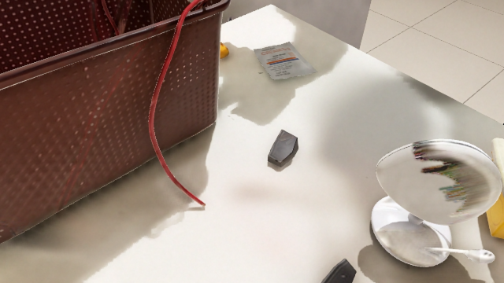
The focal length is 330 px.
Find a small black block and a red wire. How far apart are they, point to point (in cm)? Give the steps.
Small black block: at (285, 143), depth ~ 33.8 cm
Red wire: at (156, 93), depth ~ 25.4 cm
Gap across the image ~ 11.4 cm
Depth gap = 33.8 - 25.4 = 8.4 cm
Straight-line distance = sqrt(gap across the image**2 + depth gap**2) = sqrt(11.4**2 + 8.4**2) = 14.2 cm
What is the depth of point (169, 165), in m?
0.337
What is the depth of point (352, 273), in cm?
23.7
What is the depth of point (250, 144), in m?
0.353
